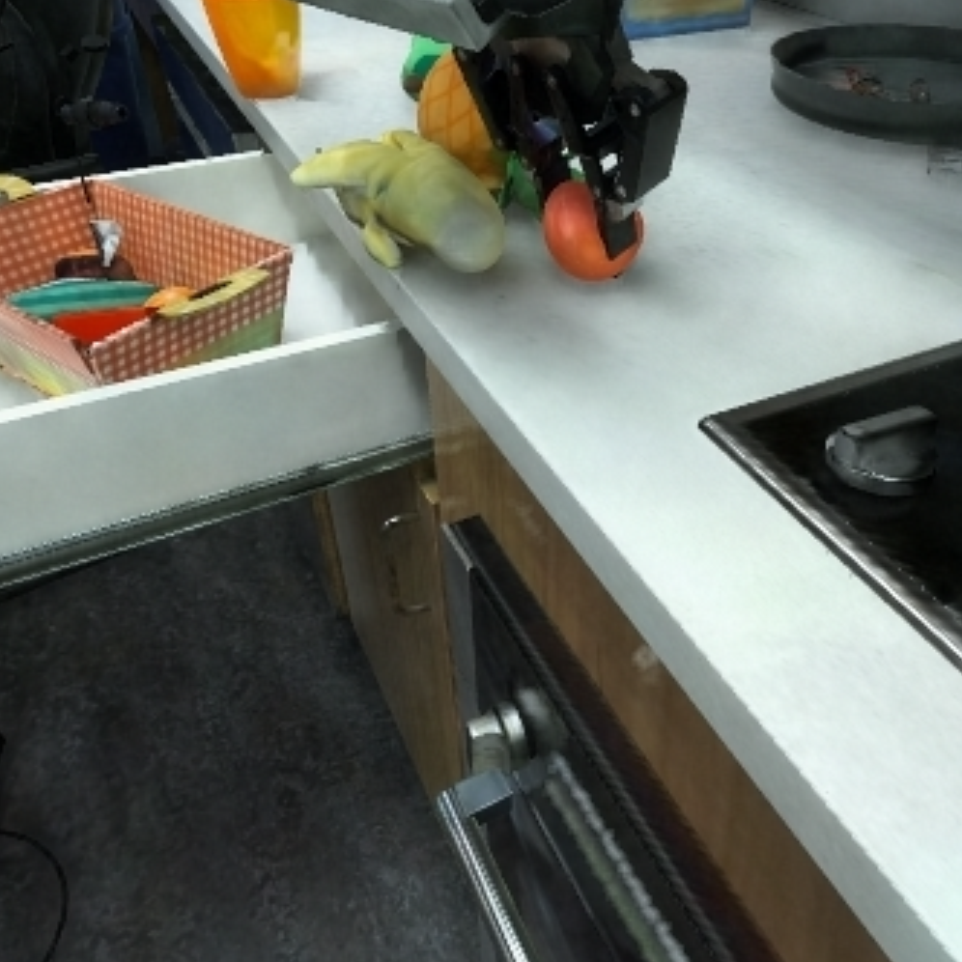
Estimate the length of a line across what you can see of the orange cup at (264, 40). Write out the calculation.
Actual size ≈ 6.7 cm
Endpoints: (217, 40), (301, 40)
Size in pixels = 301 − 217 = 84 px
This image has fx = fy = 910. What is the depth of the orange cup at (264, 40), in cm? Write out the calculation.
Distance = focal length × actual size ÷ size in pixels = 910 × 6.7 ÷ 84 = 72.6 cm
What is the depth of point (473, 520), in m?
0.560
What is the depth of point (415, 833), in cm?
119.0
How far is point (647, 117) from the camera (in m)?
0.392
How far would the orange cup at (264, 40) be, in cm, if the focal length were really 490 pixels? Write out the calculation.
Distance = focal length × actual size ÷ size in pixels = 490 × 6.7 ÷ 84 = 39.1 cm
